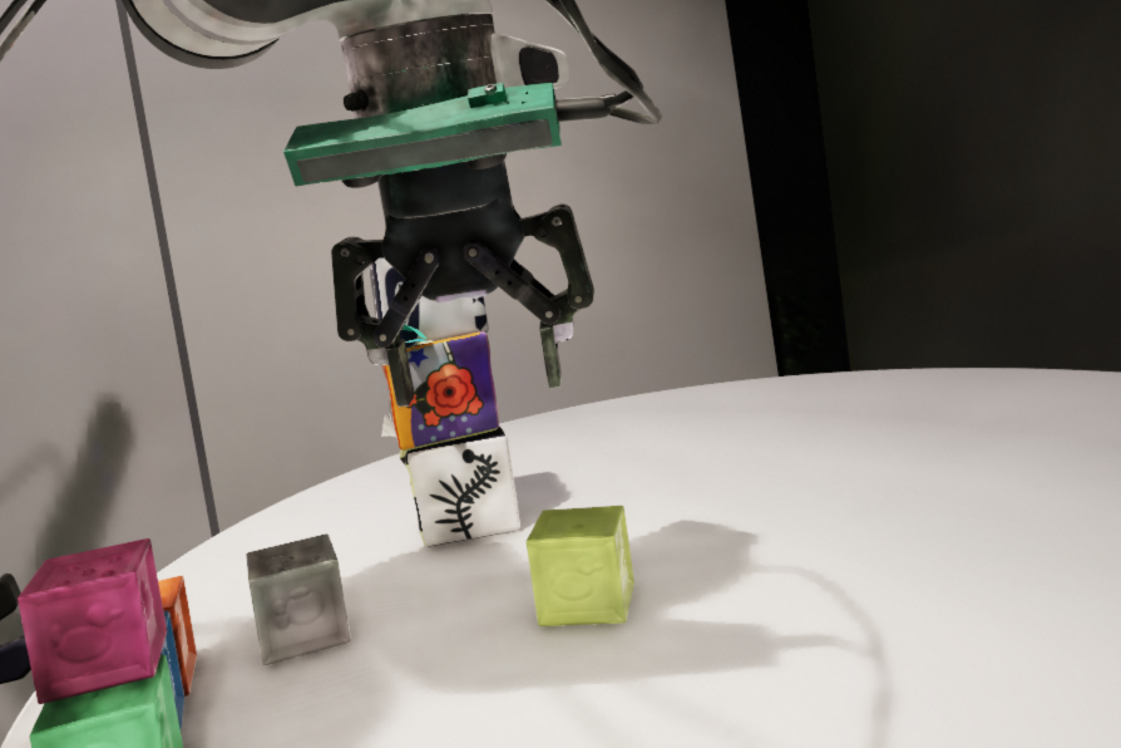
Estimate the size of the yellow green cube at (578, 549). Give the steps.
True size ≈ 7.3 cm
Edges: (576, 508), (584, 624)
Size in the image = √((584 − 576)² + (624 − 508)²) = 116 px
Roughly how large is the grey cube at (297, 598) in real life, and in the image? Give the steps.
True size ≈ 7.4 cm
Edges: (288, 542), (307, 653)
Size in the image = √((307 − 288)² + (653 − 542)²) = 113 px
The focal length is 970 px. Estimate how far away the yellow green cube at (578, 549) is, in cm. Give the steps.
Depth = focal length × true size ÷ size in the image = 970 × 7.3 ÷ 116 = 61.0 cm
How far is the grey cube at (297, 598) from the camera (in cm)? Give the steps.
Depth = focal length × true size ÷ size in the image = 970 × 7.4 ÷ 113 = 63.5 cm
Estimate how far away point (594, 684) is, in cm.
50.6
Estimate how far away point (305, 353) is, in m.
1.517
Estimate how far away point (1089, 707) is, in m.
0.425
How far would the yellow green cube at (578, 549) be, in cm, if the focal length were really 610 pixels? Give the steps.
Depth = focal length × true size ÷ size in the image = 610 × 7.3 ÷ 116 = 38.4 cm
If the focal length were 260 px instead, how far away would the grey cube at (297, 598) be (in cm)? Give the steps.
Depth = focal length × true size ÷ size in the image = 260 × 7.4 ÷ 113 = 17.0 cm
